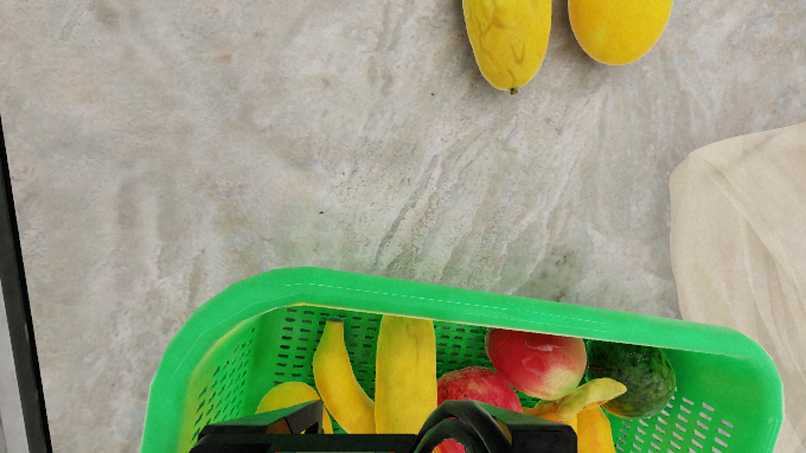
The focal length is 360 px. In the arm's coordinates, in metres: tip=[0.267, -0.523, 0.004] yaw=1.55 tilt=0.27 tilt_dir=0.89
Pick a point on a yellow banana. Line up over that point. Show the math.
Yellow banana: pixel (356, 412)
Going straight down, the gripper lands at: (376, 358)
Error right in the image ~ -0.013 m
Error up in the image ~ -0.039 m
Image right, in the arm's axes = (cos(yaw), sin(yaw)) = (cos(1.55), sin(1.55)) = (0.021, 1.000)
Image up, in the arm's axes = (-sin(yaw), cos(yaw)) = (-1.000, 0.021)
Move = error right * image right + error up * image up = -0.013 * (0.021, 1.000) + (-0.039) * (-1.000, 0.021) = (0.039, -0.014) m
New position = tip + move = (0.267, -0.523) + (0.039, -0.014) = (0.306, -0.537) m
Length of the move = sqrt(0.039**2 + (-0.014)**2) = 0.041 m
Already lined up (within 0.02 m)? 0.041 >= 0.02, so no
